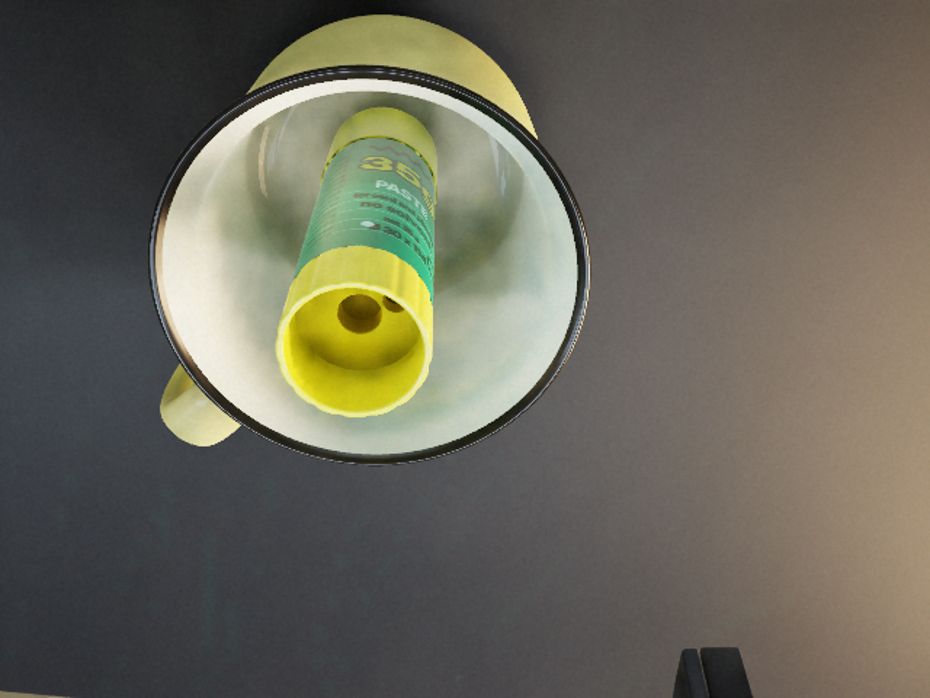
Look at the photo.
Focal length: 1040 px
### remaining fingertip advance to the green glue stick at (375,259)?
8 cm.

### In which direction and by how much should the end effector translate sideways to align with point (205,372)?
4 cm to the left, approximately.

### I want to know how far point (670,541) is from the camera.
Its depth is about 37 cm.

